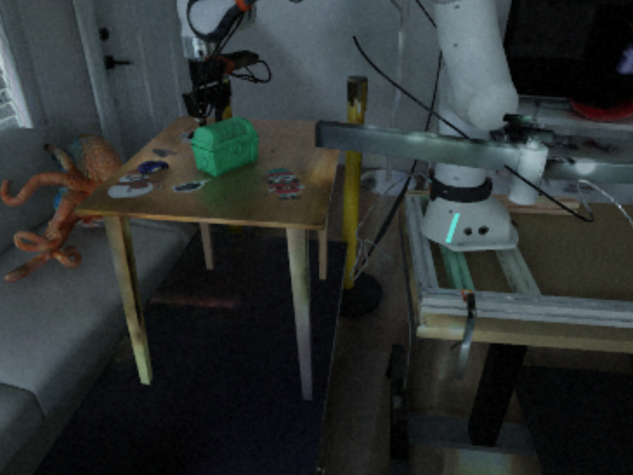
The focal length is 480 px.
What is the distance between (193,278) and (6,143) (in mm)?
893

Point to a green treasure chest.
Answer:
[208,148]

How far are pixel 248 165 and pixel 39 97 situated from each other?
4.883ft

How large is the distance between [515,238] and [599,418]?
0.736 meters

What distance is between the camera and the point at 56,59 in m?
2.126

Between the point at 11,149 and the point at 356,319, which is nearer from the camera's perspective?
the point at 11,149

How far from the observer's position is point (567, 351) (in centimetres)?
196.3

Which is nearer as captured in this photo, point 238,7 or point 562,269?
point 238,7

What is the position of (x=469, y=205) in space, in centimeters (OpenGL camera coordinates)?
(33.7, 7.2, -109.2)

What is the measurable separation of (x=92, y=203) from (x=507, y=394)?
1.181 metres

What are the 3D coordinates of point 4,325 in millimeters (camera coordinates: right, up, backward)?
(-930, -260, -1391)

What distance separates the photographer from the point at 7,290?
1.531m

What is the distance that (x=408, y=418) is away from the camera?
5.171 feet

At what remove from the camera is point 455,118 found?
105.7 centimetres

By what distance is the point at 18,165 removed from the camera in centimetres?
175.7

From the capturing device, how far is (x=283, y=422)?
3.749 ft

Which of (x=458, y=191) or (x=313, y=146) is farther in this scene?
(x=313, y=146)

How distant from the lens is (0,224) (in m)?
1.674
